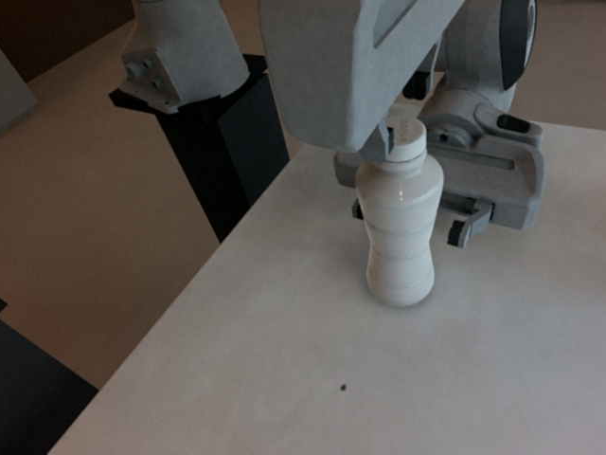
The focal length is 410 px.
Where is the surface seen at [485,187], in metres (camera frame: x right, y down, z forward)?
(0.163, -0.036, 0.365)

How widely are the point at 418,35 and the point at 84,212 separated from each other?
1811mm

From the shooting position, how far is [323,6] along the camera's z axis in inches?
5.98

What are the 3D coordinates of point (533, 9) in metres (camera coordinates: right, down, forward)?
(0.229, -0.216, 0.403)

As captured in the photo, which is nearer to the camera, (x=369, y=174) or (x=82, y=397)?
(x=369, y=174)

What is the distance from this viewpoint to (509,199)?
35.3 centimetres

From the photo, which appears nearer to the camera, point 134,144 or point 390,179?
point 390,179

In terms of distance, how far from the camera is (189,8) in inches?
21.43

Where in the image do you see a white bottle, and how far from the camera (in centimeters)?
(399, 234), 32.1 centimeters

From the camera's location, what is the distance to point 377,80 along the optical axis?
18.6 centimetres

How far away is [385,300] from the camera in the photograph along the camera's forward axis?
15.48 inches

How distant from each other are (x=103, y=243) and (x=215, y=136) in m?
1.16

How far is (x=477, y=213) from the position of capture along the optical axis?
0.36 metres

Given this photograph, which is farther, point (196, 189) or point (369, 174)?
point (196, 189)

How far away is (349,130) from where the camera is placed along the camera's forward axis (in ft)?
0.58

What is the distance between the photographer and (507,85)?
426mm

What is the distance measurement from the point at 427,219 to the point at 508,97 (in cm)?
24.1

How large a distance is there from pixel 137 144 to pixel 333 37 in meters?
2.08
